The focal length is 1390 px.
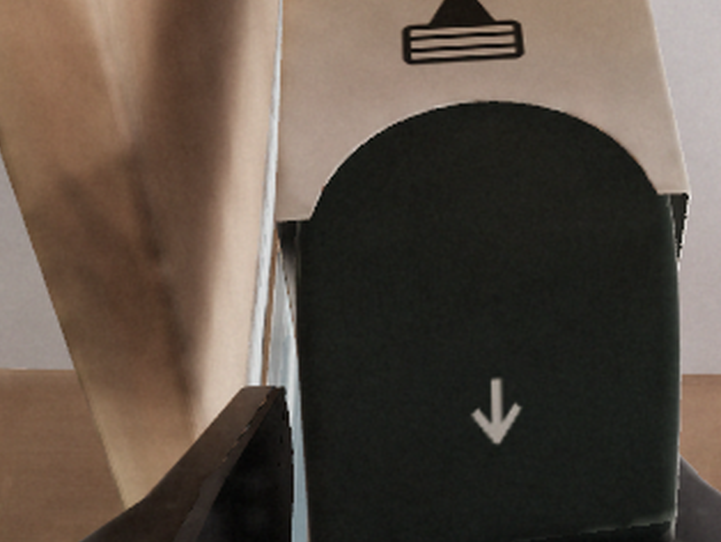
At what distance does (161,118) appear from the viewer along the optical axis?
0.461ft

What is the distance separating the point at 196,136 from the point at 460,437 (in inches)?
2.91

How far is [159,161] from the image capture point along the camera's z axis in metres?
0.139

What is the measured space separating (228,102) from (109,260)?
0.176 feet

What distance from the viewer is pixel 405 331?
0.339 ft

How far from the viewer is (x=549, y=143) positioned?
0.113 meters

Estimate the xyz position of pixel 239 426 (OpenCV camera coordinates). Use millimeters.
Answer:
(-11, 15, 133)

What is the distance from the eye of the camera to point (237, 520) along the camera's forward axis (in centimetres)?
12.0

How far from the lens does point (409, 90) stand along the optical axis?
11.8 cm

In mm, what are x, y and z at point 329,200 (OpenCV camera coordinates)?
(-2, -6, 112)

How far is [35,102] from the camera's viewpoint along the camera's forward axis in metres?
0.122

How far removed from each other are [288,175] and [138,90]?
0.92 inches

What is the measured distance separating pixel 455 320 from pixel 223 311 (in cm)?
8.3

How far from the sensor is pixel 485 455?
0.318 feet

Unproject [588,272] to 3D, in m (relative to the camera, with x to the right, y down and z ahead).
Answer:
(0.017, 0.000, 0.104)

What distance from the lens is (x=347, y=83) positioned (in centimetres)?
11.9
